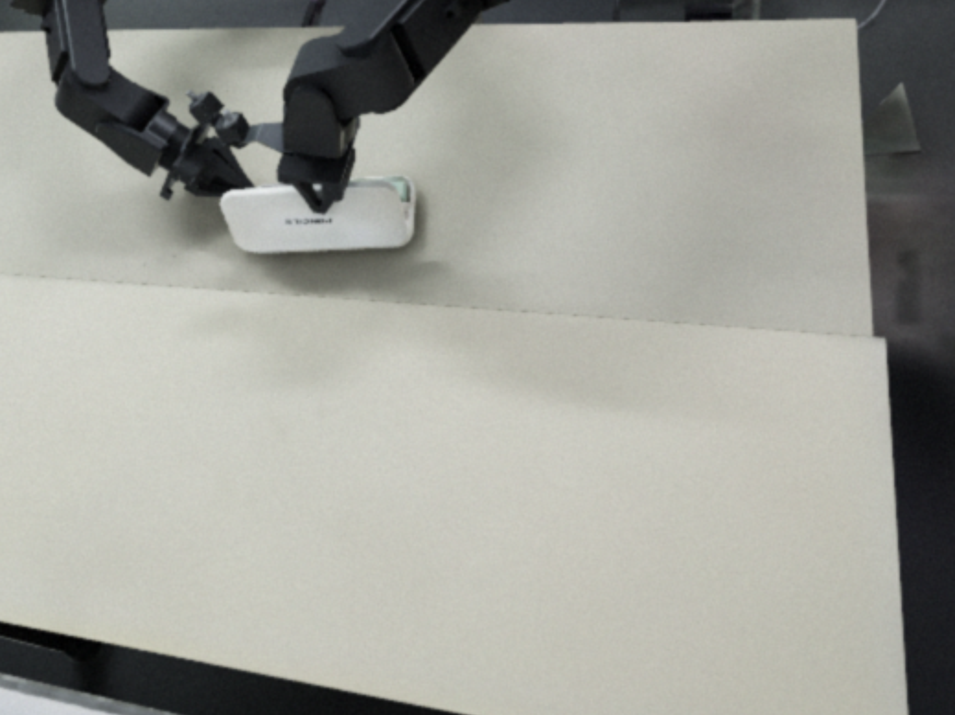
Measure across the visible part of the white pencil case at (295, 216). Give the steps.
Actual size ≈ 21.4 cm
Endpoints: (226, 221), (413, 210)
Apparent size = √((413 - 226)² + (221 - 210)²) = 187 px
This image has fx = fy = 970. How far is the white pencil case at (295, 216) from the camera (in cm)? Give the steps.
Depth = focal length · actual size / apparent size = 970 · 21.4 / 187 = 111.0 cm
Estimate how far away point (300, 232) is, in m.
1.08
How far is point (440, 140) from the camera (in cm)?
115.9
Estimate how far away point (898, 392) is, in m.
1.64
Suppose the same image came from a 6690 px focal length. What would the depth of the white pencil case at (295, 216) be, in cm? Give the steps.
Depth = focal length · actual size / apparent size = 6690 · 21.4 / 187 = 765.6 cm
